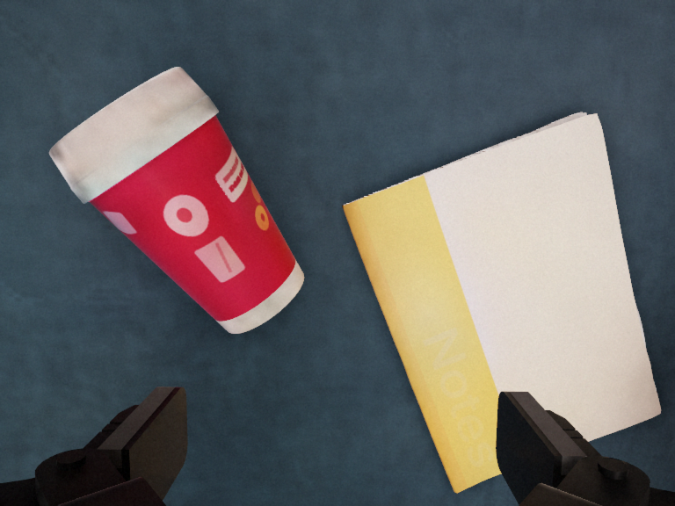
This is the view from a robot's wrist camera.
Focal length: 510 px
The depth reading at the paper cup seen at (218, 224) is 0.237 meters.
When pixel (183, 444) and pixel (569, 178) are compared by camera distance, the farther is pixel (569, 178).
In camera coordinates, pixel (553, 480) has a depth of 0.104 meters.
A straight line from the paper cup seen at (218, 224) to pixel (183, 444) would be 0.119 meters long.
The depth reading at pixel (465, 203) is 0.296 meters.
